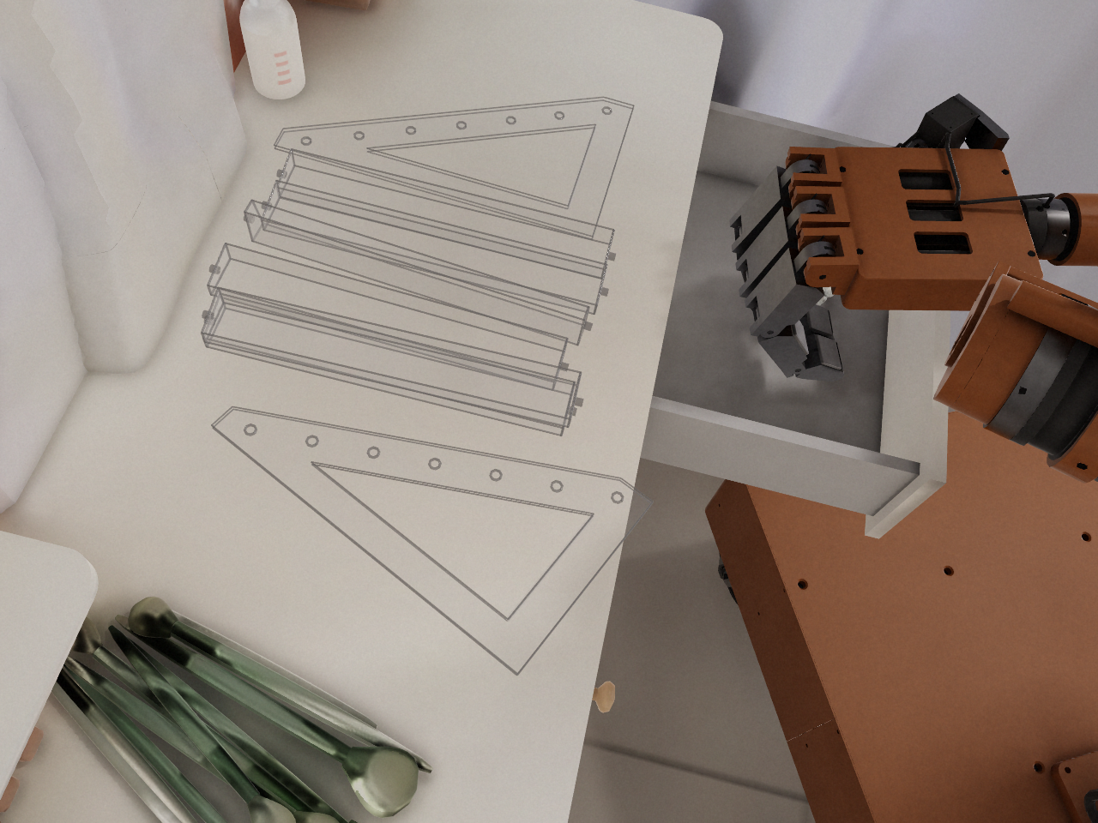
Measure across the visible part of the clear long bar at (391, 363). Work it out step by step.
Physical size ≈ 3.9 cm
Edges: (386, 385), (399, 329)
Size in pixels = √((399 − 386)² + (385 − 329)²) = 57 px
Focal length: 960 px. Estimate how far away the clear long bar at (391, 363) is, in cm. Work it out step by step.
Depth = focal length × physical size / size in pixels = 960 × 3.9 / 57 = 65.7 cm
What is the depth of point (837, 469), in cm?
71.7
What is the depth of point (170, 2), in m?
0.61
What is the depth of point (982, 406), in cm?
48.4
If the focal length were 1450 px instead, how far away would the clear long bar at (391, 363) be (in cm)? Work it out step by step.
Depth = focal length × physical size / size in pixels = 1450 × 3.9 / 57 = 99.2 cm
